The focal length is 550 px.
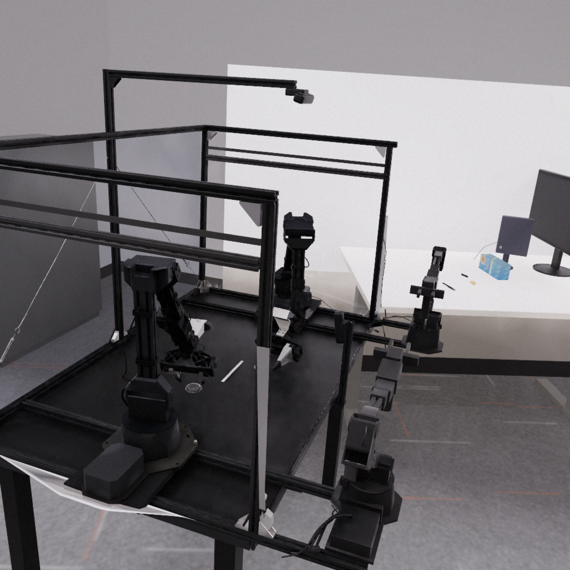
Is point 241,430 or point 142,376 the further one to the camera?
point 241,430

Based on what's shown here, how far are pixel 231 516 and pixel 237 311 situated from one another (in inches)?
41.91

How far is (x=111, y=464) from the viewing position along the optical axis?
3.718ft

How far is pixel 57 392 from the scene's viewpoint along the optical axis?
1.53 m

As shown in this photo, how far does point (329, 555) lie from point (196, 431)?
0.50 metres

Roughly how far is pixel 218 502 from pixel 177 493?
92 mm

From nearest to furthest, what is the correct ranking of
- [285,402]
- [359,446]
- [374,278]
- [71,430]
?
1. [359,446]
2. [71,430]
3. [285,402]
4. [374,278]

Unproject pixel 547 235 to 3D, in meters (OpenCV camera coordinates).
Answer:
(1.358, -0.255, 2.856)

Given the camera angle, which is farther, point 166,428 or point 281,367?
point 281,367

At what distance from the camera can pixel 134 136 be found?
1691 mm

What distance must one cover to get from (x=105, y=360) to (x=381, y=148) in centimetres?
115.7

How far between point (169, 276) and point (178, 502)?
46.3cm

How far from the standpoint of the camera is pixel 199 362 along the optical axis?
1.49m

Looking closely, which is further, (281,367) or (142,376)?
(281,367)

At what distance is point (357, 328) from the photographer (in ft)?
6.78

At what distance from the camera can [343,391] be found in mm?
1581

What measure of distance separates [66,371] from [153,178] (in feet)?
3.03

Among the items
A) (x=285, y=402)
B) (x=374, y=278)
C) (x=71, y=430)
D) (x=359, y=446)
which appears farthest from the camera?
(x=374, y=278)

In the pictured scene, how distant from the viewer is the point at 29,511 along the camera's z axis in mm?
1440

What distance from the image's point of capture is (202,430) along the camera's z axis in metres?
1.40

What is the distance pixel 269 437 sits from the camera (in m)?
1.39

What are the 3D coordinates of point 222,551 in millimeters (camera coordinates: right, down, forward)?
(-134, 576, 1195)

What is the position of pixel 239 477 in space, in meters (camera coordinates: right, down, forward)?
(-0.103, 0.433, 1.243)
